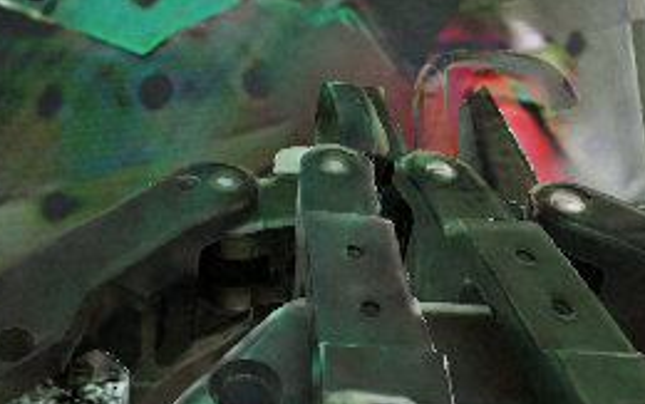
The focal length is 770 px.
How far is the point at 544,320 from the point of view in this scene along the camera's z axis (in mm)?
91

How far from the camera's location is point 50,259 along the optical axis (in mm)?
99

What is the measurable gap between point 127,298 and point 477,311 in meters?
0.045

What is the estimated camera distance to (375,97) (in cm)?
16.3

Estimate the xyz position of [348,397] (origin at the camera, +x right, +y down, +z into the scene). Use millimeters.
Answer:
(2, 17, 74)

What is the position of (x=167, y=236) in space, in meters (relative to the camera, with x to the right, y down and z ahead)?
(-0.022, 0.005, 0.107)

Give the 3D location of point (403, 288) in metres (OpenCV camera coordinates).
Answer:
(0.009, 0.009, 0.092)

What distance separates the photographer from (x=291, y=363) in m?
0.091

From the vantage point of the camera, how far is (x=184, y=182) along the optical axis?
11.8 cm

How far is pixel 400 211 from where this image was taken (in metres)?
0.131

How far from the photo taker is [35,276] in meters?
0.096

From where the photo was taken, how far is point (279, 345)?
0.092m

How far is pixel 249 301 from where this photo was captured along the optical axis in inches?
4.82
